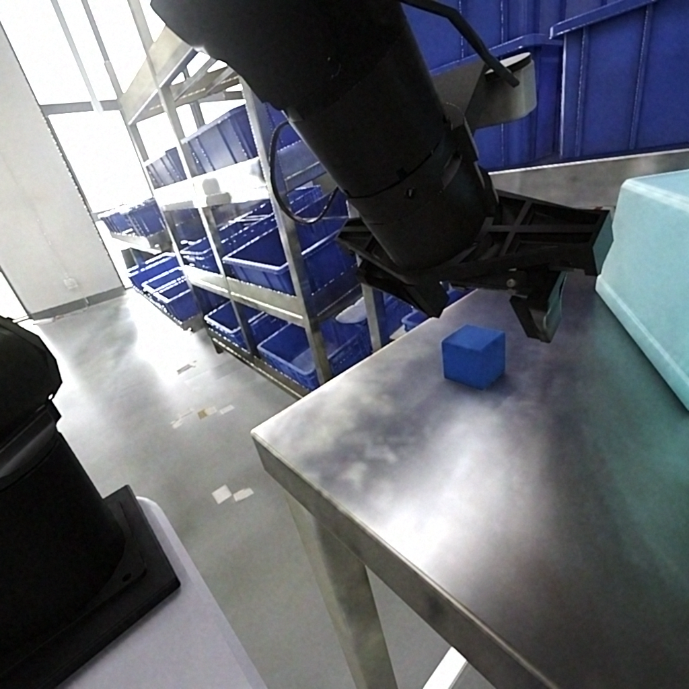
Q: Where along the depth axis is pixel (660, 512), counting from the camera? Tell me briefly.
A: About 6.6 inches from the camera.
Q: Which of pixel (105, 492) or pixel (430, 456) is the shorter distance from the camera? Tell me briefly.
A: Should be pixel (430, 456).
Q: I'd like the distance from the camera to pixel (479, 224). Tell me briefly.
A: Approximately 7.2 inches.
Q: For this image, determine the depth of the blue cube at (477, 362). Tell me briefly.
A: Estimated at 10.2 inches.
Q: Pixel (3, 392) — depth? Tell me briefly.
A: Depth: 6.8 inches.
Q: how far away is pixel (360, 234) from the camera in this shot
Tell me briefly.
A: 9.9 inches or so.
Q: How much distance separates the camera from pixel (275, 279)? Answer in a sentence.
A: That's 49.9 inches.
